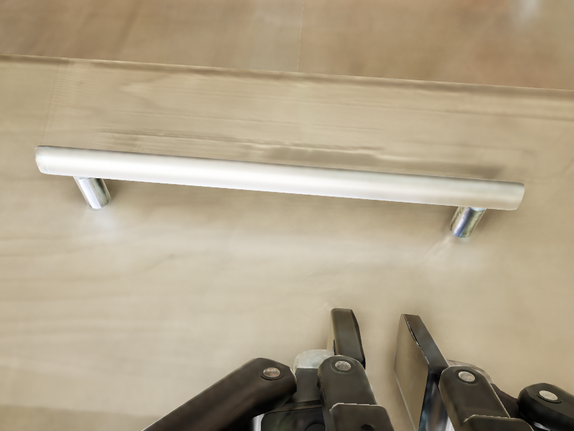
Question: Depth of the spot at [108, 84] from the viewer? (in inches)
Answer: roughly 10.0 inches

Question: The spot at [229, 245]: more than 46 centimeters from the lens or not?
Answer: no

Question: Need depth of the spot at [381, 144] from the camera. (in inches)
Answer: roughly 9.1 inches

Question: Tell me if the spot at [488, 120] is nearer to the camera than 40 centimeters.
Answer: yes

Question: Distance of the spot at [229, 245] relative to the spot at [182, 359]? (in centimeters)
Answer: roughly 4.9 centimeters

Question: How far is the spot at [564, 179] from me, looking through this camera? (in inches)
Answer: roughly 8.7 inches

